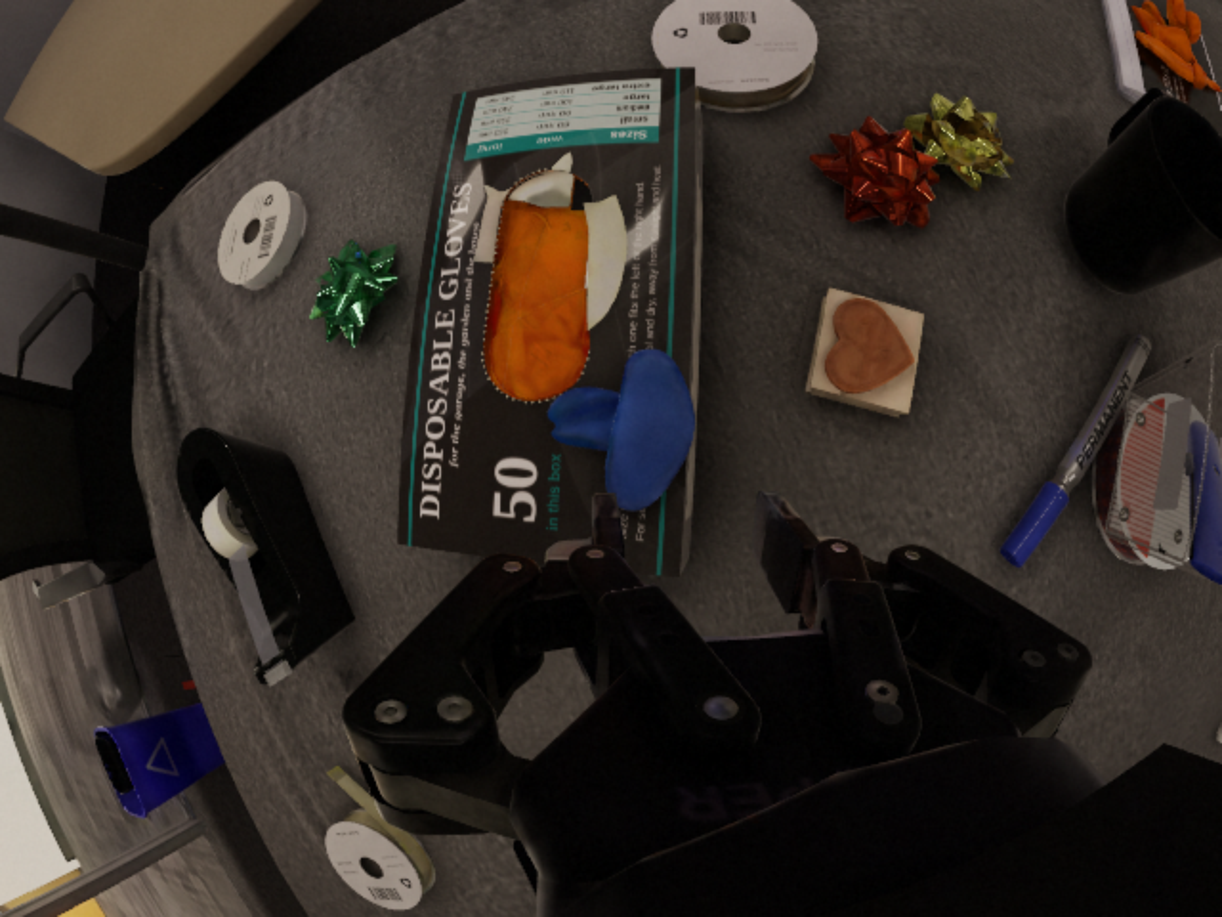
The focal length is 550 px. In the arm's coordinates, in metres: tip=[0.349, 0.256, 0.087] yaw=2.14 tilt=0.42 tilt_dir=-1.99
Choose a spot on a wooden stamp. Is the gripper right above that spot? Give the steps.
Wooden stamp: at (841, 365)
Where the gripper would land: (699, 502)
Error right in the picture ~ 0.067 m
Error up in the picture ~ 0.064 m
Picture right, in the arm's axes = (cos(yaw), sin(yaw)) = (cos(2.14), sin(2.14)) = (-0.539, 0.842)
Picture up, in the arm's axes = (-sin(yaw), cos(yaw)) = (-0.842, -0.539)
Move = error right * picture right + error up * picture up = 0.067 * (-0.539, 0.842) + 0.064 * (-0.842, -0.539) = (-0.090, 0.022) m
Goal = tip + move = (0.349, 0.256) + (-0.090, 0.022) = (0.259, 0.278) m
Distance to move = sqrt((-0.090)**2 + 0.022**2) = 0.093 m
Lined up (within 0.02 m)? 0.093 >= 0.02, so no
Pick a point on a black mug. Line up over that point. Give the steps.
Black mug: at (1137, 228)
Where the gripper would land: (699, 502)
Error right in the picture ~ 0.230 m
Error up in the picture ~ 0.133 m
Picture right, in the arm's axes = (cos(yaw), sin(yaw)) = (cos(2.14), sin(2.14)) = (-0.539, 0.842)
Picture up, in the arm's axes = (-sin(yaw), cos(yaw)) = (-0.842, -0.539)
Move = error right * picture right + error up * picture up = 0.230 * (-0.539, 0.842) + 0.133 * (-0.842, -0.539) = (-0.236, 0.122) m
Goal = tip + move = (0.349, 0.256) + (-0.236, 0.122) = (0.113, 0.378) m
Distance to move = sqrt((-0.236)**2 + 0.122**2) = 0.266 m
Lined up before moving (within 0.02 m)? 0.266 >= 0.02, so no
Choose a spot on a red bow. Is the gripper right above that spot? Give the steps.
Red bow: at (890, 159)
Where the gripper would land: (699, 502)
Error right in the picture ~ 0.105 m
Error up in the picture ~ 0.173 m
Picture right, in the arm's axes = (cos(yaw), sin(yaw)) = (cos(2.14), sin(2.14)) = (-0.539, 0.842)
Picture up, in the arm's axes = (-sin(yaw), cos(yaw)) = (-0.842, -0.539)
Move = error right * picture right + error up * picture up = 0.105 * (-0.539, 0.842) + 0.173 * (-0.842, -0.539) = (-0.202, -0.005) m
Goal = tip + move = (0.349, 0.256) + (-0.202, -0.005) = (0.147, 0.251) m
Distance to move = sqrt((-0.202)**2 + (-0.005)**2) = 0.202 m
Lined up (within 0.02 m)? 0.202 >= 0.02, so no
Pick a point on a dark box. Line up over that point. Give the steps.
Dark box: at (451, 444)
Where the gripper would land: (699, 502)
Error right in the picture ~ -0.105 m
Error up in the picture ~ 0.025 m
Picture right, in the arm's axes = (cos(yaw), sin(yaw)) = (cos(2.14), sin(2.14)) = (-0.539, 0.842)
Picture up, in the arm's axes = (-sin(yaw), cos(yaw)) = (-0.842, -0.539)
Move = error right * picture right + error up * picture up = -0.105 * (-0.539, 0.842) + 0.025 * (-0.842, -0.539) = (0.036, -0.102) m
Goal = tip + move = (0.349, 0.256) + (0.036, -0.102) = (0.385, 0.154) m
Distance to move = sqrt(0.036**2 + (-0.102)**2) = 0.108 m
Lined up before moving (within 0.02 m)? 0.108 >= 0.02, so no
